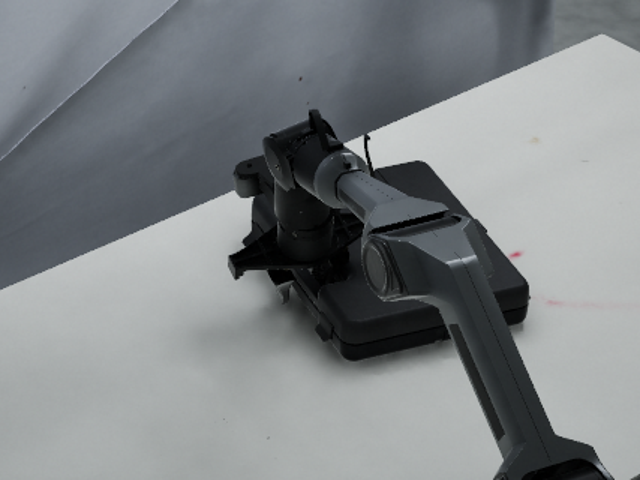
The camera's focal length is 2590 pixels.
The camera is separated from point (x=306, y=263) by 2.68 m.
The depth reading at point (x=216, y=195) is 3.39 m.
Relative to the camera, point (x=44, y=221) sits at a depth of 3.19 m.
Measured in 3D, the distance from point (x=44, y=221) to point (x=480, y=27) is 0.78 m.
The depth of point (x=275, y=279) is 2.69 m.
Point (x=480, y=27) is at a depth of 3.65 m.
